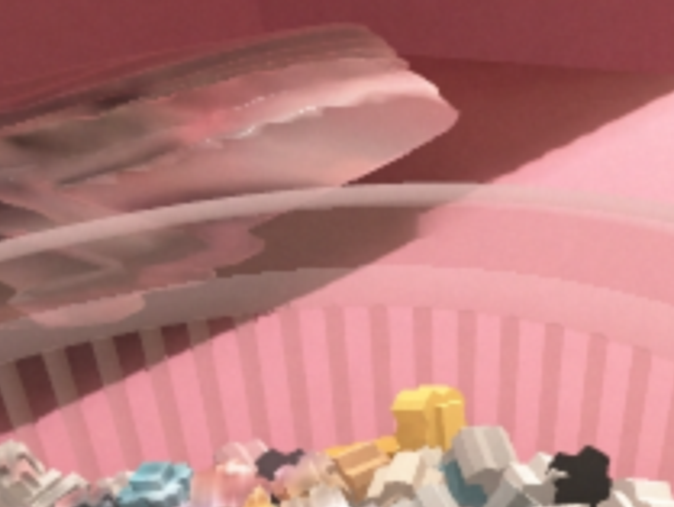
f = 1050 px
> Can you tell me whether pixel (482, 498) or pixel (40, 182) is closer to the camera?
pixel (482, 498)
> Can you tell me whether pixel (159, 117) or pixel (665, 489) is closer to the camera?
pixel (665, 489)
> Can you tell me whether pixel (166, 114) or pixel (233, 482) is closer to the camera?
pixel (233, 482)
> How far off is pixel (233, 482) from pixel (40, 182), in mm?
105
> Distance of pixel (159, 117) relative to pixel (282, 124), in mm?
24
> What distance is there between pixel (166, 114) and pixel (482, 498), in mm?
132
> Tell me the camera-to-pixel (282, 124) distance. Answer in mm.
223
